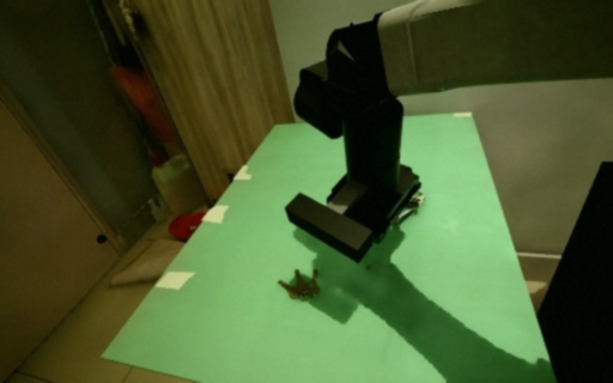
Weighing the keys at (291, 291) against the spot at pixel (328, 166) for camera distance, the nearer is the keys at (291, 291).
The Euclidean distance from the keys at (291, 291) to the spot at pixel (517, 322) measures 0.25 m.
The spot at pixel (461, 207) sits 0.48 m from the camera.
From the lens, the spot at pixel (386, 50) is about 0.21 m away.
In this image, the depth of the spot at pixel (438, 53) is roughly 0.19 m.
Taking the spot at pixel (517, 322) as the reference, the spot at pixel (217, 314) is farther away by 0.08 m.
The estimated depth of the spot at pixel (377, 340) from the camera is 0.34 m.
